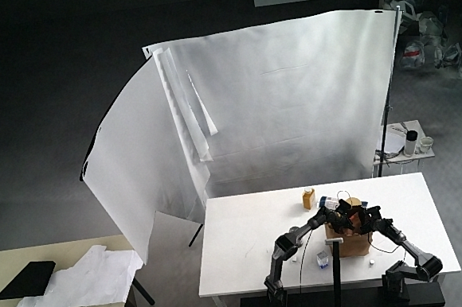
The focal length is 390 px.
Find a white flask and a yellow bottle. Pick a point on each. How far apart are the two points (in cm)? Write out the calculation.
White flask: pixel (409, 141), depth ≈ 269.0 cm
Yellow bottle: pixel (306, 201), depth ≈ 239.3 cm
Difference across the image ≈ 85.2 cm
Depth difference = 269.0 − 239.3 = 29.7 cm
Distance = √(difference across the image² + depth difference²) = √(85.2² + 29.7²) = 90.2 cm
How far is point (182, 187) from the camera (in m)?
2.601
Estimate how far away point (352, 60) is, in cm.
227.7
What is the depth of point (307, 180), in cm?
302.1
